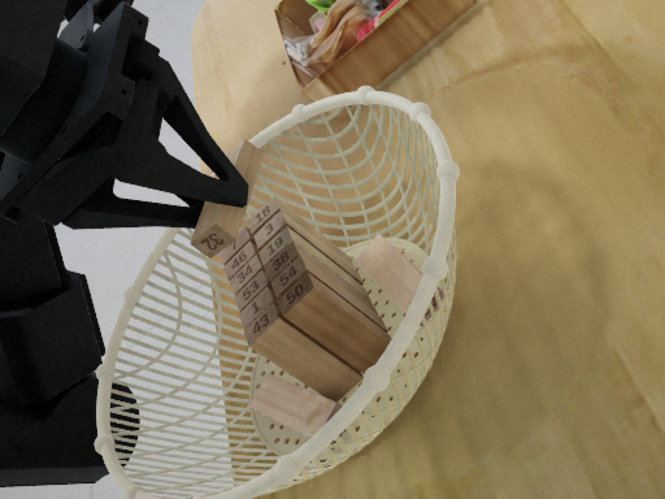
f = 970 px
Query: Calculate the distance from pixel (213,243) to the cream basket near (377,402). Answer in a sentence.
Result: The real-world distance between pixel (213,243) and the cream basket near (377,402) is approximately 11.8cm.
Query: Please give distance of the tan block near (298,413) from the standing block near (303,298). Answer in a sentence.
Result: From the tan block near (298,413) to the standing block near (303,298) it is 7.4cm.
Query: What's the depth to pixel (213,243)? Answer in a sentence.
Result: Pixel (213,243) has a depth from the camera of 47.6cm.
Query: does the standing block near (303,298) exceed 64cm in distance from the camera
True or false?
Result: False.
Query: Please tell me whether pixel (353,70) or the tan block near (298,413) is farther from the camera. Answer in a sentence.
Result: Out of pixel (353,70) and the tan block near (298,413), the one further from the camera is pixel (353,70).
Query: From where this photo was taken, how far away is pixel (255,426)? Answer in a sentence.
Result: Looking through the camera, pixel (255,426) is about 55.2cm away.
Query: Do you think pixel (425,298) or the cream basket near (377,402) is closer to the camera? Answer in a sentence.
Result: Of pixel (425,298) and the cream basket near (377,402), nearest the camera position is pixel (425,298).
